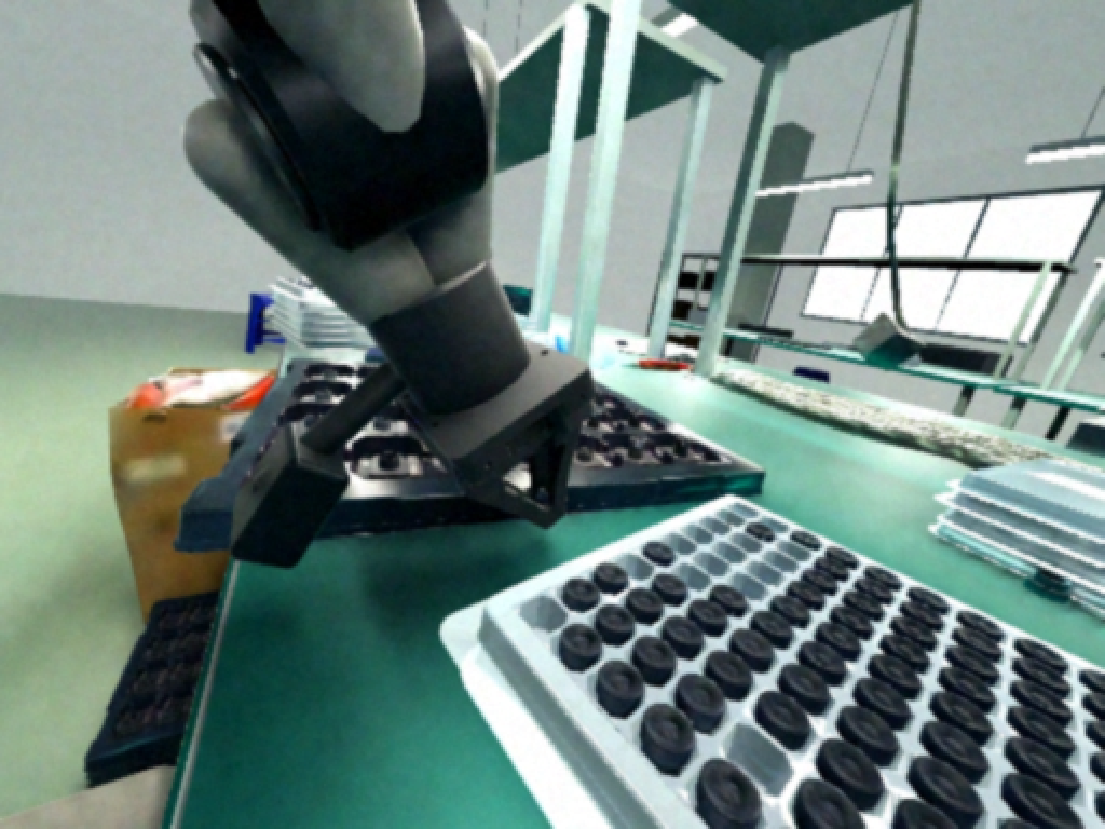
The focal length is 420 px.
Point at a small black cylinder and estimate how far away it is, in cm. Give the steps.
Position in the image: (581, 655)
Endpoints: (559, 648), (602, 648)
Span in the image = 602 - 559 = 43 px
Real span ≈ 1.4 cm
Depth = focal length * real span / span in the image = 420 * 1.4 / 43 = 13.7 cm
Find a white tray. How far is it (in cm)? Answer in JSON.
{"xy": [598, 782], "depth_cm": 11.0}
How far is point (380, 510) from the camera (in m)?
0.236
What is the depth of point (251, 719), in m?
0.135
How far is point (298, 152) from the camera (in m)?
0.090
